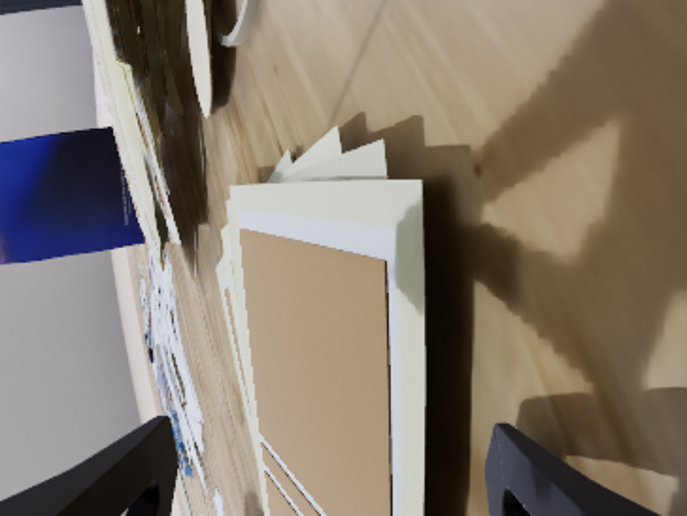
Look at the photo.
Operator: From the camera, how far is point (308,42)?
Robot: 192 mm.
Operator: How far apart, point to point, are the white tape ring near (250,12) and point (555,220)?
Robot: 191 mm.
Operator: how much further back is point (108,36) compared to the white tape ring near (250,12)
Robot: 95 mm.
